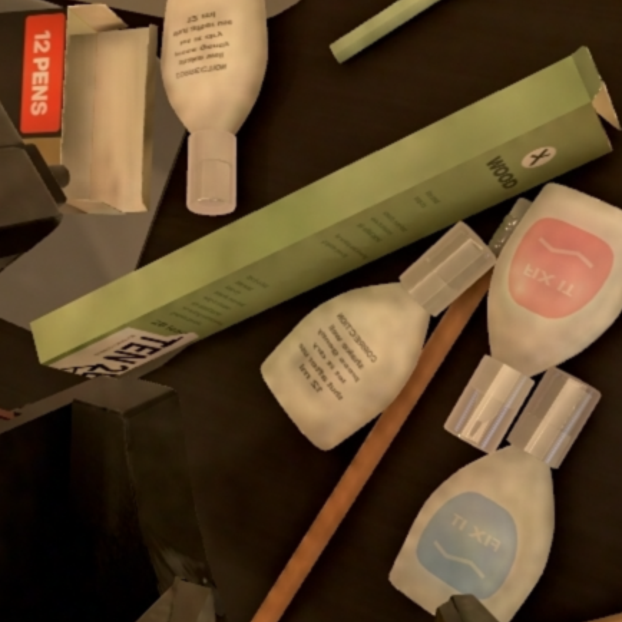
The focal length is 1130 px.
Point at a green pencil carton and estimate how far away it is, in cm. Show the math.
Location: (456, 161)
Edge pixels: (58, 368), (607, 93)
Span in the image = √((607 − 58)² + (368 − 93)²) = 614 px
Actual span ≈ 18.6 cm
Distance from the camera = focal length × actual span ÷ span in the image = 1130 × 18.6 ÷ 614 = 34.2 cm
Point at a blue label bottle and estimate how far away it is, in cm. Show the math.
Location: (505, 546)
Edge pixels: (425, 502), (542, 569)
Span in the image = √((542 − 425)² + (569 − 502)²) = 135 px
Actual span ≈ 3.8 cm
Distance from the camera = focal length × actual span ÷ span in the image = 1130 × 3.8 ÷ 135 = 31.8 cm
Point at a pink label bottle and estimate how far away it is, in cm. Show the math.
Location: (594, 248)
Edge pixels: (516, 371), (601, 200)
Span in the image = √((601 − 516)² + (371 − 200)²) = 191 px
Actual span ≈ 5.3 cm
Distance from the camera = focal length × actual span ÷ span in the image = 1130 × 5.3 ÷ 191 = 31.4 cm
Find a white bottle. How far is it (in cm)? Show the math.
Location: (205, 20)
Edge pixels: (160, 57), (267, 57)
Span in the image = 267 − 160 = 107 px
Actual span ≈ 3.8 cm
Distance from the camera = focal length × actual span ÷ span in the image = 1130 × 3.8 ÷ 107 = 40.1 cm
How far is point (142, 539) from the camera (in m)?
0.209
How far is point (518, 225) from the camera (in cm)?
32.9
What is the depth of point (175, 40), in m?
0.384
